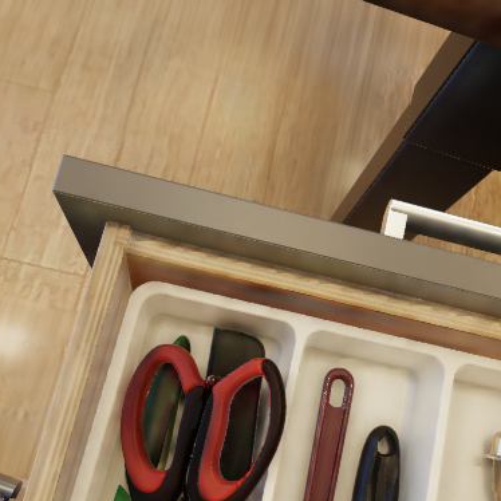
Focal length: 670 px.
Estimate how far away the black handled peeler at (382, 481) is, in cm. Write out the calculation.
Real span ≈ 2.7 cm
Edge pixels: (355, 479), (400, 483)
Apparent span = √((400 - 355)² + (483 - 479)²) = 45 px
Distance from the camera = focal length · real span / apparent span = 670 · 2.7 / 45 = 40.2 cm
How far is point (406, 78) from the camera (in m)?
1.379
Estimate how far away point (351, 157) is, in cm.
131.0
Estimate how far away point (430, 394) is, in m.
0.407
